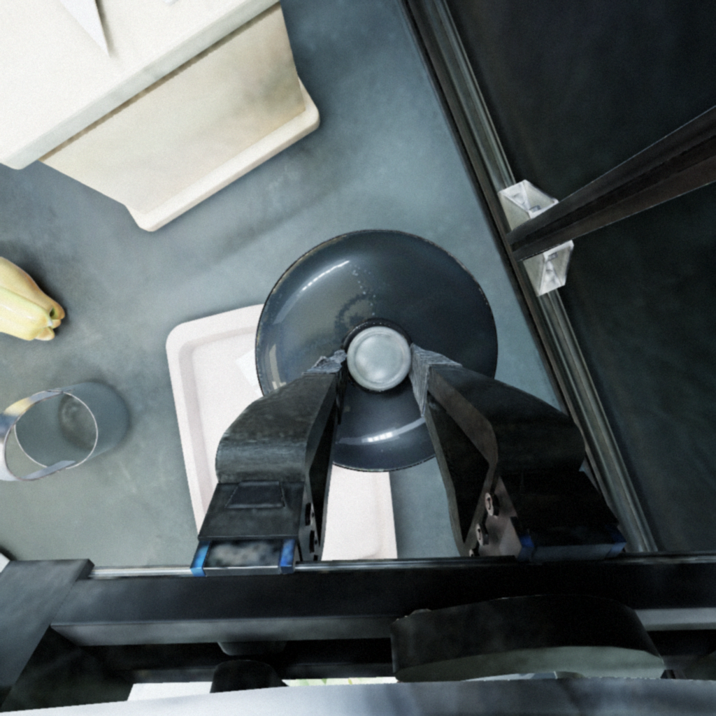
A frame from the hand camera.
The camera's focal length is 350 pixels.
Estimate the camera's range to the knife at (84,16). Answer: 5 inches
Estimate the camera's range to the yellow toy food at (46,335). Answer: 10 inches
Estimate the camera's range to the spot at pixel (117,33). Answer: 6 inches
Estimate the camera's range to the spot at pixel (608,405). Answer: 10 inches
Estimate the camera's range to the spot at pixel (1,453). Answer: 8 inches
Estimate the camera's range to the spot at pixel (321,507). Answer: 4 inches
